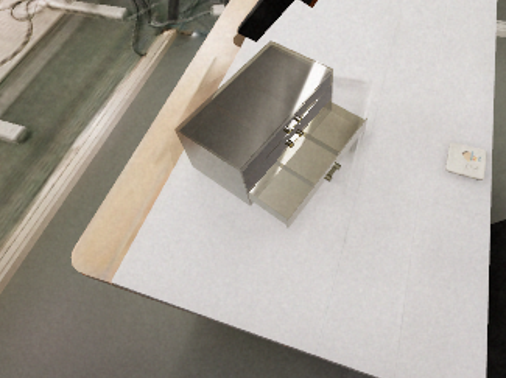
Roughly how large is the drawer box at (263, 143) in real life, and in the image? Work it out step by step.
True span ≈ 25.3 cm
Endpoints: (222, 188), (332, 69)
Apparent span = √((332 − 222)² + (188 − 69)²) = 162 px
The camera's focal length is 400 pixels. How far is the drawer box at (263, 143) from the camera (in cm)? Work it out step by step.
Depth = focal length × true span / apparent span = 400 × 25.3 / 162 = 62.5 cm
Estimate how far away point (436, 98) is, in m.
0.717
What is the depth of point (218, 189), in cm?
63.9
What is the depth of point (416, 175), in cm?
62.9
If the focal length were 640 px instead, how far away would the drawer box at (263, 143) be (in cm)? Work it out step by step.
Depth = focal length × true span / apparent span = 640 × 25.3 / 162 = 100.0 cm
